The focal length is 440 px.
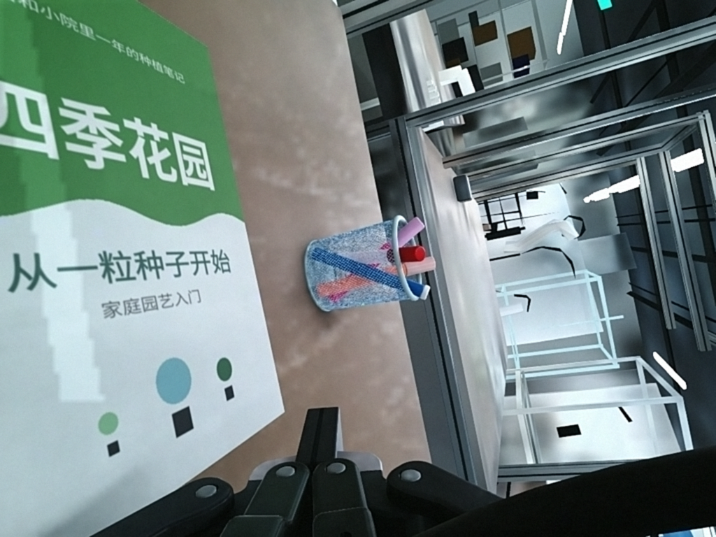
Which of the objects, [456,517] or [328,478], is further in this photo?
[328,478]

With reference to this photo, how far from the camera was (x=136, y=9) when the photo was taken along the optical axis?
0.226 meters

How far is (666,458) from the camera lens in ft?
0.112

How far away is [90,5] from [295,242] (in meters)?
0.278

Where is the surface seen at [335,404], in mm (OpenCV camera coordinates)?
(-24, 145, 468)

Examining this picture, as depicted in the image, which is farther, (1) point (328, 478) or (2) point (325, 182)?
(2) point (325, 182)

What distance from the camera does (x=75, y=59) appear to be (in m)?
0.185

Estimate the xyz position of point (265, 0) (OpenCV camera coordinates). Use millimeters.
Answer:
(-105, -305, 500)

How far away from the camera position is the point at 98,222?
0.181 meters

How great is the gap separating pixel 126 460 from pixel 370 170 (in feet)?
2.163

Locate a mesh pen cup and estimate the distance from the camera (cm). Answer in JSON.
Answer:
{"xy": [310, 276], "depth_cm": 47.0}

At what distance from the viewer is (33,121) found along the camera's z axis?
0.536 ft

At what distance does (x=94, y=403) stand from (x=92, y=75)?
13.8 cm

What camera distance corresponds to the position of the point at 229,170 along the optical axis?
10.95 inches

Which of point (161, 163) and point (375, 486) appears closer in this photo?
point (375, 486)

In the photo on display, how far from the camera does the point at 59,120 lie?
6.80 inches

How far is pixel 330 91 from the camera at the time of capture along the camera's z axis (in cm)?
65.3

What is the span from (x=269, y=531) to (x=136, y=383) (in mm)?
124
